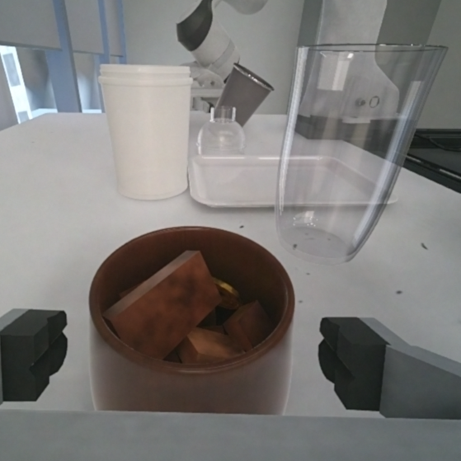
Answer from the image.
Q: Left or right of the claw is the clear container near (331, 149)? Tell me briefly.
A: Easy: right.
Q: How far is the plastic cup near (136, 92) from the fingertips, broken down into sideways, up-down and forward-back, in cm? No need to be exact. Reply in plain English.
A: To get to the plastic cup near (136, 92): 6 centimeters to the left, 13 centimeters up and 19 centimeters forward.
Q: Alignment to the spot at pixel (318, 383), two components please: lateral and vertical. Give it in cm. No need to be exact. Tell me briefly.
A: It needs 6 centimeters to the right and 5 centimeters down.
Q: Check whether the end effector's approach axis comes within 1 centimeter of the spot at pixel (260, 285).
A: nope
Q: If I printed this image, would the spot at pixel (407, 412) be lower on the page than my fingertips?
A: Yep.
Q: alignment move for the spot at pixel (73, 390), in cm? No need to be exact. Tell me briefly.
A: Move 6 centimeters to the left and 5 centimeters down.
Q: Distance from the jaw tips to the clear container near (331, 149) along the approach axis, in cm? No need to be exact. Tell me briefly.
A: Estimated 10 centimeters.
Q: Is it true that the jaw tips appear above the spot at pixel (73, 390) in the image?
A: Yep.
